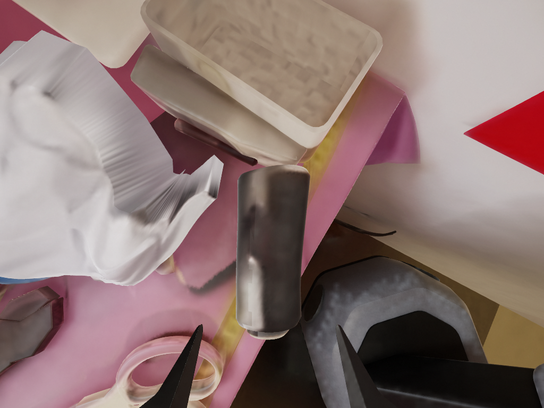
Pick the nearer of the crumpled white cloth near (x=110, y=199) and the dark red rod near (x=192, y=130).
In this photo, of the crumpled white cloth near (x=110, y=199) and the dark red rod near (x=192, y=130), the one closer to the camera is the crumpled white cloth.

what is distance of the flat box near (x=217, y=121) to the camera
Measure in cm.
In camera coordinates, the flat box near (x=217, y=121) has a depth of 14.0 centimetres.

Camera-to-point at (x=95, y=85) range, in cm?
The distance between the camera and the point at (x=95, y=85) comes out to 10.7 centimetres.

how far between the crumpled white cloth near (x=110, y=199) and the dark red rod near (x=192, y=130)
Measure in cm.
The crumpled white cloth near (x=110, y=199) and the dark red rod near (x=192, y=130) sit about 8.4 centimetres from each other.

From where this photo was taken, how far away is the point at (x=275, y=291), in cm?
From the look of it, the point at (x=275, y=291) is 12.5 centimetres from the camera.

Find the depth of the point at (x=248, y=234). Measure in cm.
In camera coordinates, the point at (x=248, y=234) has a depth of 13.2 centimetres.

